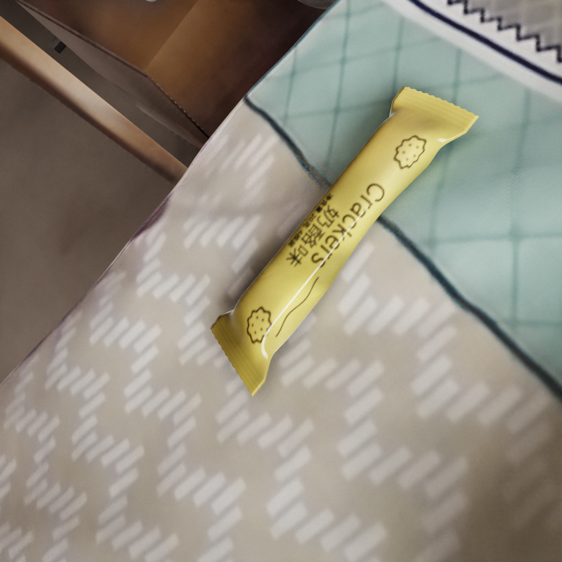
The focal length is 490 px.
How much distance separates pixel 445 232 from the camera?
0.546ft

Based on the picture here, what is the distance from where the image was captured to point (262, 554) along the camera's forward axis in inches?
6.65

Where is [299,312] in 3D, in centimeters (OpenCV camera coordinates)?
(0.7, 1.1, 18.0)

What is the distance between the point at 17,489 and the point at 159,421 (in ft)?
0.278

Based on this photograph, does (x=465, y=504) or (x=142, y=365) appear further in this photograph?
(x=142, y=365)

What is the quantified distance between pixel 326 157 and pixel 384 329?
0.265ft

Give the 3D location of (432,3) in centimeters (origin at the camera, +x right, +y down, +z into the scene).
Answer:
(6.5, -11.8, 20.9)

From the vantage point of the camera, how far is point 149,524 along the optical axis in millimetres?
189

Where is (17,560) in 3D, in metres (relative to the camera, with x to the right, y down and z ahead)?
(-0.115, 0.122, 0.214)

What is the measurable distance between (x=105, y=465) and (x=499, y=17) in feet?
0.804

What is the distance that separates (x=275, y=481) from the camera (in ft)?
0.571

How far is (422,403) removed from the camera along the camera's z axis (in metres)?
0.162

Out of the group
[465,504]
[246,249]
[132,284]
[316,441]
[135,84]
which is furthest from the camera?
[135,84]

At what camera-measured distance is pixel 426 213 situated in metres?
0.172

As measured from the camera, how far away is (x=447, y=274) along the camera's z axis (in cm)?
16.4

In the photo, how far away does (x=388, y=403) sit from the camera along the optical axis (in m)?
0.166

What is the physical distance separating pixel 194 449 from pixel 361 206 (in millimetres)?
114

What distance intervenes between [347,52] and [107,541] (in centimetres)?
23.1

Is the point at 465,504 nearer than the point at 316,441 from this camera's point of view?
Yes

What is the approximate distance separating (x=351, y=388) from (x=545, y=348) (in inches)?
2.48

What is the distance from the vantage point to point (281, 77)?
0.237m

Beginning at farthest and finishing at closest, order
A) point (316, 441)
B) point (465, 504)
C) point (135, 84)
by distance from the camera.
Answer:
point (135, 84)
point (316, 441)
point (465, 504)
